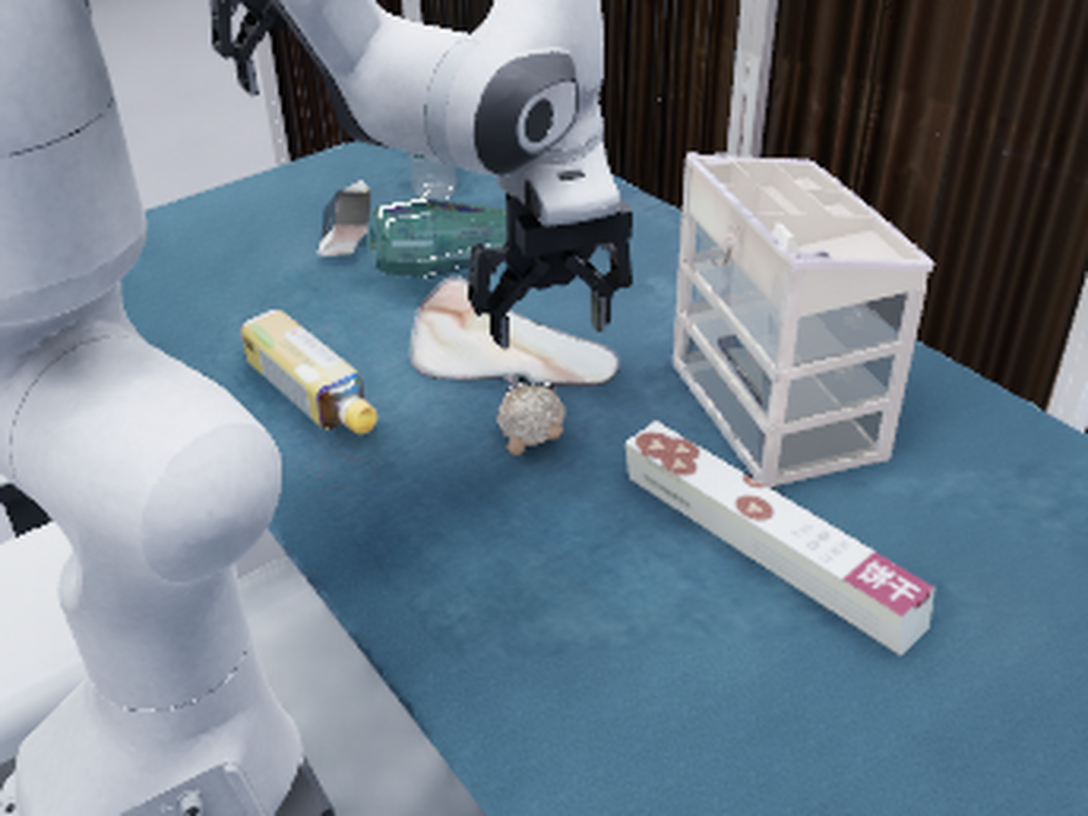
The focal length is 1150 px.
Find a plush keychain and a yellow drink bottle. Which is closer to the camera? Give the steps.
Plush keychain: pixel (529, 415), depth ≈ 113.4 cm
Yellow drink bottle: pixel (264, 336), depth ≈ 125.6 cm
Depths: 113.4 < 125.6
Closer to the camera: plush keychain
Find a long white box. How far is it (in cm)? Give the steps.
Location: (668, 476)
Edges: (626, 446), (929, 628)
Size in the image = √((929 - 626)² + (628 - 446)²) = 353 px
Actual size ≈ 30.3 cm
Distance from the camera = focal length · actual size / size in the image = 1150 · 30.3 / 353 = 98.7 cm
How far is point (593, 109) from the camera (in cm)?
91.6
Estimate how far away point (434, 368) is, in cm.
127.4
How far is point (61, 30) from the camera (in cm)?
51.0
